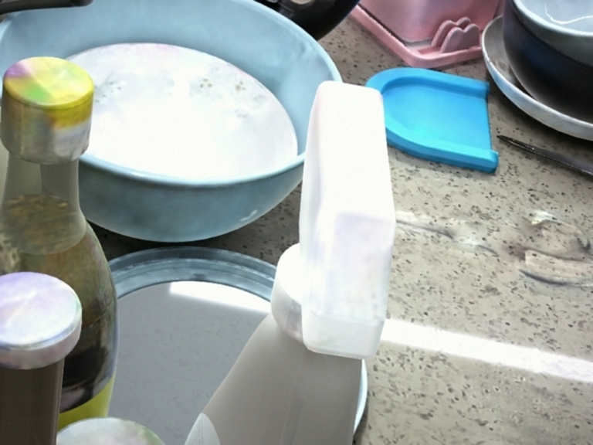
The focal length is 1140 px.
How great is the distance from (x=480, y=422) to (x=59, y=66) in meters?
0.357

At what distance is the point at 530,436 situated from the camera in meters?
0.643

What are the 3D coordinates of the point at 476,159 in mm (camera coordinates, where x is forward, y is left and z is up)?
(825, -131, 46)

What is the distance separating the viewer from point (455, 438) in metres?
0.631

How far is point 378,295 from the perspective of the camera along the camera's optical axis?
0.314 metres

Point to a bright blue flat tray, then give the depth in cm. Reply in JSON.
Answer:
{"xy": [449, 132], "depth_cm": 86.0}

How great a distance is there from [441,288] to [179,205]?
7.70 inches

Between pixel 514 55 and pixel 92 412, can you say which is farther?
pixel 514 55

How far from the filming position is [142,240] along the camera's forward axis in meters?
0.704

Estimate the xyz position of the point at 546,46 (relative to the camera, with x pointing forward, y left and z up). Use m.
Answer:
(0.843, -0.185, 0.130)

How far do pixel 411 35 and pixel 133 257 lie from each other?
36.2 cm

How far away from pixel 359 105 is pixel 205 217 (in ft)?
0.952

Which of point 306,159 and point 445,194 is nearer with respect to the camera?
point 306,159

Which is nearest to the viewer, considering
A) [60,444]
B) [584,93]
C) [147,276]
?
[60,444]

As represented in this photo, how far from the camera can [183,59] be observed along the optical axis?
77.5 cm

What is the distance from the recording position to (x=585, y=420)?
66.1 centimetres

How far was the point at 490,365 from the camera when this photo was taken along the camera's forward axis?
68.0 cm

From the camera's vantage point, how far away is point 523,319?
0.718 m
